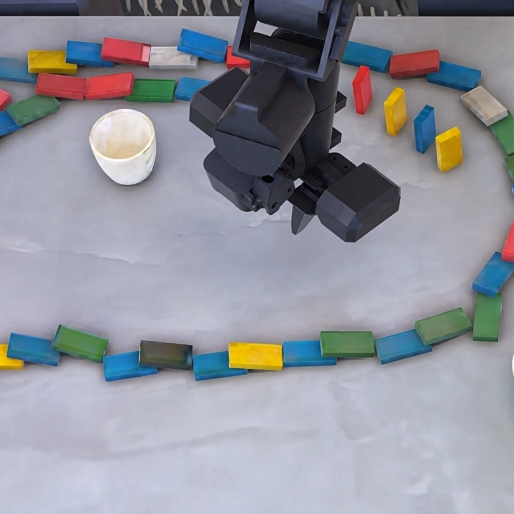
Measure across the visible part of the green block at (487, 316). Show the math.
Physical size ~ 2.2 cm
Edge pixels: (474, 315), (500, 318)
Size in the image = sqrt((500 - 474)**2 + (318 - 315)**2) = 26 px
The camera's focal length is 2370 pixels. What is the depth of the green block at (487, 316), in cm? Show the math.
Distance from the camera = focal length * physical size / size in the image = 2370 * 2.2 / 26 = 200.5 cm
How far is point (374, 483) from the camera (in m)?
1.90
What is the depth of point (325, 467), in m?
1.92
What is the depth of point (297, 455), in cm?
192.5
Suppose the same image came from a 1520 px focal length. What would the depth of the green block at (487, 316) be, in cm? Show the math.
Distance from the camera = focal length * physical size / size in the image = 1520 * 2.2 / 26 = 128.6 cm
